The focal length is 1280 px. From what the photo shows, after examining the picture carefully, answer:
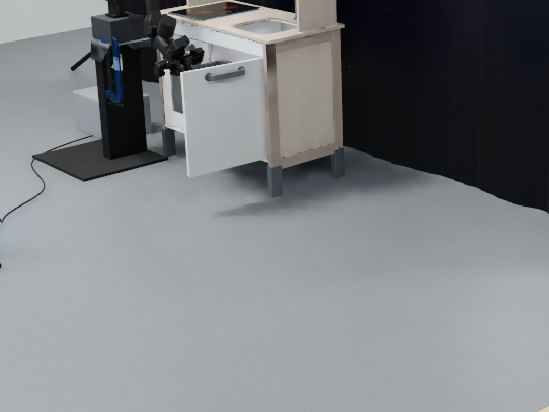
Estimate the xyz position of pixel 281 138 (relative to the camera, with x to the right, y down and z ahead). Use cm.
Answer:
(2.3, -23.4, 442.2)

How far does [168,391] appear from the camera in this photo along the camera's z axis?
3165mm

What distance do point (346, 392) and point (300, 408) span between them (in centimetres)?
13.5

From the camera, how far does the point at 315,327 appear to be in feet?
11.377

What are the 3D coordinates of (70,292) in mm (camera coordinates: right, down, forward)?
(-596, 251, 3764)

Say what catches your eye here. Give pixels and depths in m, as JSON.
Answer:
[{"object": "white cabinet door", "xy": [227, 133], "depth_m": 4.310}]

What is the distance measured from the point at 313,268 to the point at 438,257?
15.12 inches

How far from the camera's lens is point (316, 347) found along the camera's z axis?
11.000 feet

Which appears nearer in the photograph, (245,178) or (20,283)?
(20,283)

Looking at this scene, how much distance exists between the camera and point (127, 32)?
15.423 ft

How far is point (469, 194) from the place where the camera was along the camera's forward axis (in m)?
4.405

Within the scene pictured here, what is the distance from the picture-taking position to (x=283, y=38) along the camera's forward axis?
4.287 m

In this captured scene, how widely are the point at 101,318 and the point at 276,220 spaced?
34.16 inches

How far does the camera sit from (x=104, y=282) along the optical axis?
3817 millimetres

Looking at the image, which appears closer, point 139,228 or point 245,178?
point 139,228

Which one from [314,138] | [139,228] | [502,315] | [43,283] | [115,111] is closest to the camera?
[502,315]

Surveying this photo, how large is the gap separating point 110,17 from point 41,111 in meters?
1.042

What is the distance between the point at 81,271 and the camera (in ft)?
12.812
